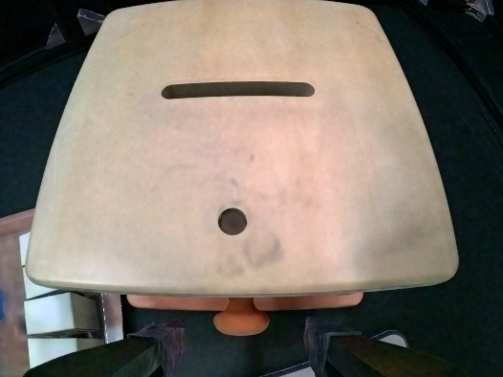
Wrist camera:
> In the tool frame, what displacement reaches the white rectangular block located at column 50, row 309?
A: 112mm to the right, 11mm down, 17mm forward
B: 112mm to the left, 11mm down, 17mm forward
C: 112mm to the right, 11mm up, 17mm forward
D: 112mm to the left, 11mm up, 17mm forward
B
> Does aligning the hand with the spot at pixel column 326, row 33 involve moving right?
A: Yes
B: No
A
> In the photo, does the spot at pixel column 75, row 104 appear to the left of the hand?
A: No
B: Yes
B
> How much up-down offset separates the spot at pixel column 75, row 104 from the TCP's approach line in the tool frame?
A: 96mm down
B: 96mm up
B
